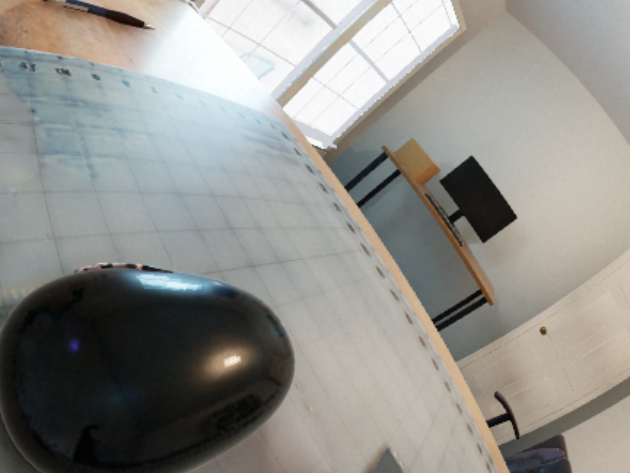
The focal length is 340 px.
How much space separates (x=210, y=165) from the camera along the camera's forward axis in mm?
218

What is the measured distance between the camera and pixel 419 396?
23.3cm

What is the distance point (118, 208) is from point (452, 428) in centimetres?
29.1

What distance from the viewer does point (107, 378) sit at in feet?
0.20

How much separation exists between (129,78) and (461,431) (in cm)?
39.9

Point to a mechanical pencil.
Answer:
(76, 5)

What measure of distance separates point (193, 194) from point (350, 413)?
149 millimetres

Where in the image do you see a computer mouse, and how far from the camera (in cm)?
(166, 386), 7.0 cm

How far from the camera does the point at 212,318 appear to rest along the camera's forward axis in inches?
3.61

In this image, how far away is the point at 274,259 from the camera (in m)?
0.20

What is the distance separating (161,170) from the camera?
0.582 ft

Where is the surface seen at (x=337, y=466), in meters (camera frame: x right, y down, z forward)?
(0.013, 0.106, 0.135)

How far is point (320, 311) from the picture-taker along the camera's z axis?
20.5 cm

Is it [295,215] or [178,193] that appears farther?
[295,215]

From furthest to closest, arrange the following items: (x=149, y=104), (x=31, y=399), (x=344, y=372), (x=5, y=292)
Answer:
(x=149, y=104) → (x=344, y=372) → (x=5, y=292) → (x=31, y=399)

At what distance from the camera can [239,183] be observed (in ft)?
0.76

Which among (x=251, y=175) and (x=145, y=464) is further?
(x=251, y=175)

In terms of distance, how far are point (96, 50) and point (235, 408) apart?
0.938ft

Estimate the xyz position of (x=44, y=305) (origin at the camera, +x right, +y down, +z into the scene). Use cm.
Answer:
(-6.7, 1.5, 6.6)
